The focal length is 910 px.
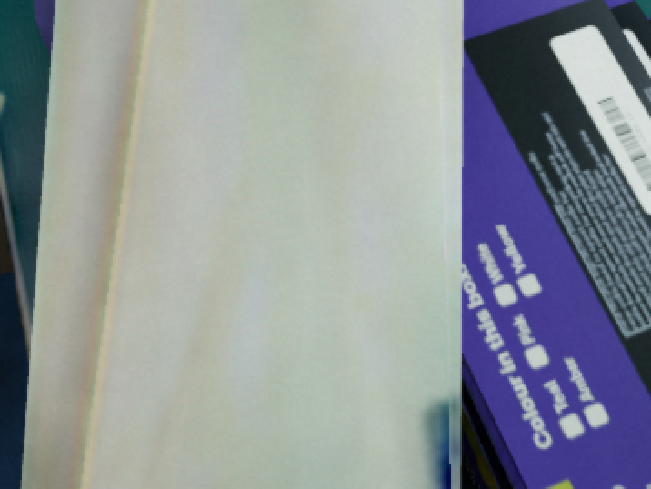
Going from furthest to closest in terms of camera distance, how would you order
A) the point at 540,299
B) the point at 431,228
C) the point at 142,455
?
the point at 540,299
the point at 431,228
the point at 142,455

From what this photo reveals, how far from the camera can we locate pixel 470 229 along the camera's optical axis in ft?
0.685

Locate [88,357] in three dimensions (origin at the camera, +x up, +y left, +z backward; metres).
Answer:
(-0.017, 0.036, -0.136)

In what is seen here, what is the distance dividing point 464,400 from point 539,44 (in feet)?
0.294

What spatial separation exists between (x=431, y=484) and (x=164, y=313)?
4.6cm

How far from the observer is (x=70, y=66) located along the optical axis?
15.5cm

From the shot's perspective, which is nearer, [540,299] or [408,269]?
[408,269]

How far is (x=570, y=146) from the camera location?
220mm

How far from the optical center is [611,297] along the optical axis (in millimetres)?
209

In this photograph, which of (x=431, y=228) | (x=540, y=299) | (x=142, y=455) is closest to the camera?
(x=142, y=455)

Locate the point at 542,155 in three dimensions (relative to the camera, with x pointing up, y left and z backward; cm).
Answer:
(2.1, -5.1, -21.8)

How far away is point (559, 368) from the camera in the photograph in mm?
201

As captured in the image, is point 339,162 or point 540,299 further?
point 540,299

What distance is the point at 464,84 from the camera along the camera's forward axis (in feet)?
0.725

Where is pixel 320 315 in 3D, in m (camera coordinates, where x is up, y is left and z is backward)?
(-0.011, 0.001, -0.135)

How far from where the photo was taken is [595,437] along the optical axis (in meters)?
0.197

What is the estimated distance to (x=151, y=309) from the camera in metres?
0.133

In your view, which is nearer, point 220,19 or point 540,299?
point 220,19

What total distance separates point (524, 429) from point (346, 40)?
9.3cm

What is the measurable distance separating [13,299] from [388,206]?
3.234ft

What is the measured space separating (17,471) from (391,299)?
0.944 metres

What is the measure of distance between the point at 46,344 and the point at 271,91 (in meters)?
0.054

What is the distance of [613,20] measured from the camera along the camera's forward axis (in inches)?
9.20
